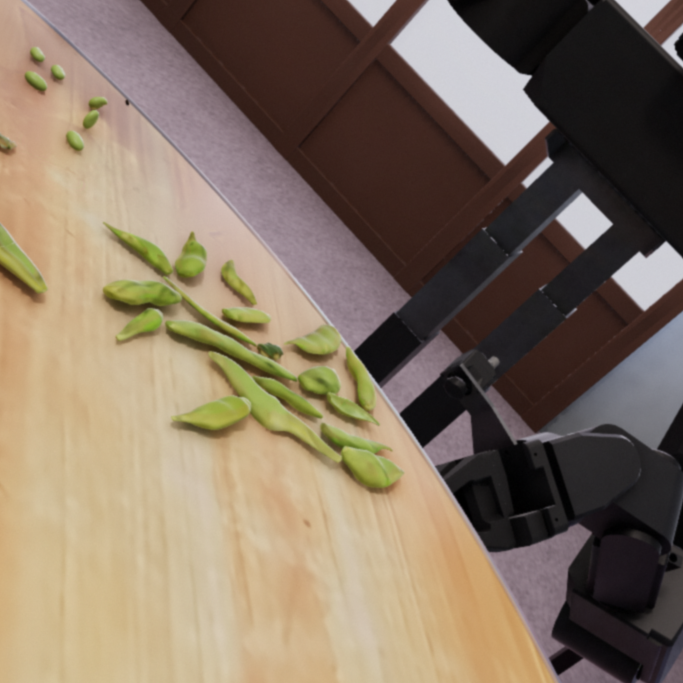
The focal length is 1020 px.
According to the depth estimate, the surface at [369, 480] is 515 mm from the camera.
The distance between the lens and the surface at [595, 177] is 1128 mm.
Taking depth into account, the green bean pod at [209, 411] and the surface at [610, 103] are 673 mm apart.
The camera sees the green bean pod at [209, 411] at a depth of 449 mm.
